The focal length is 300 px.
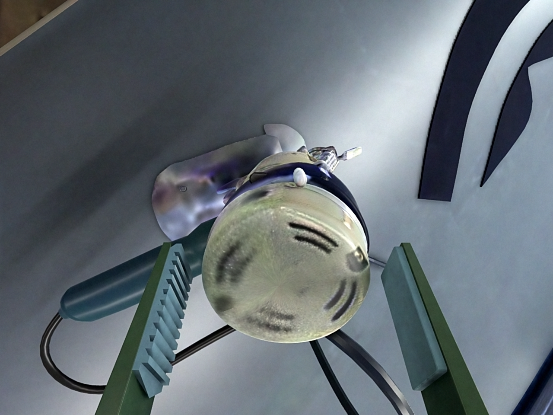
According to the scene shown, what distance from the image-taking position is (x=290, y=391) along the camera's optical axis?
0.366m

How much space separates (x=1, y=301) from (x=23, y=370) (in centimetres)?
6.2

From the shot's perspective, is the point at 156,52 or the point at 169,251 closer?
the point at 169,251

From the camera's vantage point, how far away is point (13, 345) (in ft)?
0.786

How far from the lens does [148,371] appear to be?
0.305ft

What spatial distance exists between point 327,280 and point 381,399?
0.435 m

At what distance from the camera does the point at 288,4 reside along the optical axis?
0.945ft

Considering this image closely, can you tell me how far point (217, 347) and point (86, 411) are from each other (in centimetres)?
12.5

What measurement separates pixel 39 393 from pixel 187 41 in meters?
0.325

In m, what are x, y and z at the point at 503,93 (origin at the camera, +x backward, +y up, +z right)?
(-0.444, 0.170, 0.339)

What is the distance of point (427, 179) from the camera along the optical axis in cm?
40.1

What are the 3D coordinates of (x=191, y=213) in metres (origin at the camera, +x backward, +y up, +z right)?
(-0.273, -0.005, -0.078)

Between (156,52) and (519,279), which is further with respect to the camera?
(519,279)

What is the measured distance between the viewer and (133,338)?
9.2cm

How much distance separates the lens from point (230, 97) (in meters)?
0.279

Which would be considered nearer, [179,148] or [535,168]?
[179,148]

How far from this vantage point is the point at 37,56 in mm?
217
